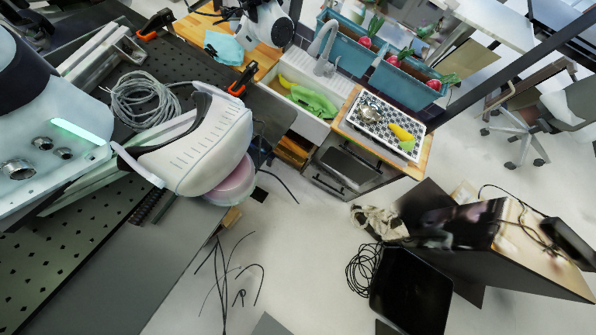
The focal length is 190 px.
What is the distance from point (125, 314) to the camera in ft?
0.961

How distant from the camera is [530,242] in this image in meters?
0.816

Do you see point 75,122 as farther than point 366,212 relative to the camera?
No

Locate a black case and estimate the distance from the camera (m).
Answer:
[393, 298], 0.914 m

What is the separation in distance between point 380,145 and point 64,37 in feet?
3.020

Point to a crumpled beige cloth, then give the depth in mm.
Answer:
(390,232), 1170 mm

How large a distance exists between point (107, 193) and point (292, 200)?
0.888 meters

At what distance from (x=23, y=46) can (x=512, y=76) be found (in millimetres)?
958

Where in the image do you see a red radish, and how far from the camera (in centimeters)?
(394, 61), 66.8 centimeters

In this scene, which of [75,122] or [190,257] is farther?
[190,257]

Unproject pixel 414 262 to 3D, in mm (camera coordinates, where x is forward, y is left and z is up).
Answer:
(1004, -615, -504)

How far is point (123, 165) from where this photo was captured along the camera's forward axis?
270mm

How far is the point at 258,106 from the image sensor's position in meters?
0.489

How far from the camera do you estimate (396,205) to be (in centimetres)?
129.2

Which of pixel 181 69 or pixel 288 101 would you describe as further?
pixel 288 101

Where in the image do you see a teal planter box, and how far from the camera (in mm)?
[412, 71], 719 mm

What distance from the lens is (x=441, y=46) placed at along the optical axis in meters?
1.617

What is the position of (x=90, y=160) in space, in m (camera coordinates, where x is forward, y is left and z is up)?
(0.303, 0.332, 0.012)

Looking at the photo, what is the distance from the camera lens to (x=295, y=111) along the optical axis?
50.9 centimetres

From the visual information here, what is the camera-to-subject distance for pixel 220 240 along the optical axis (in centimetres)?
99.6

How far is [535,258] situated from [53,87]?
1.500m
